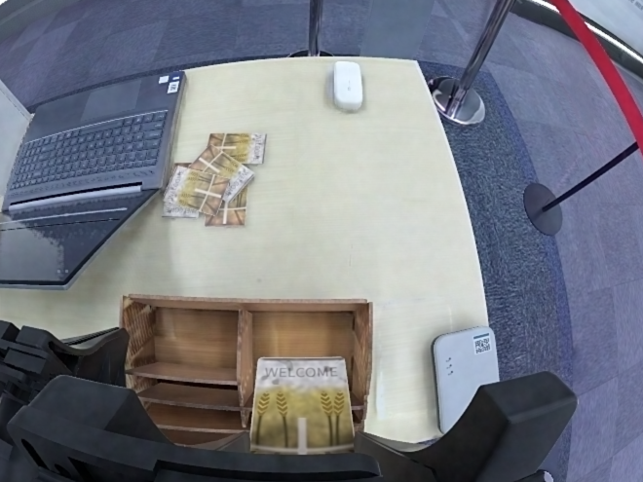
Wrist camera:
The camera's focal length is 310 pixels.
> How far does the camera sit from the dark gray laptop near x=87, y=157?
The dark gray laptop near x=87, y=157 sits about 0.38m away.
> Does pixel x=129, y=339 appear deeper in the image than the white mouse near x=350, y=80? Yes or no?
No.
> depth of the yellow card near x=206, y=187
Its depth is about 0.39m.
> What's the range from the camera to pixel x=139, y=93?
That's 0.43m.
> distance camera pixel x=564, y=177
About 1.39m from the camera.
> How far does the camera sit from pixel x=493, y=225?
1.25m, roughly.
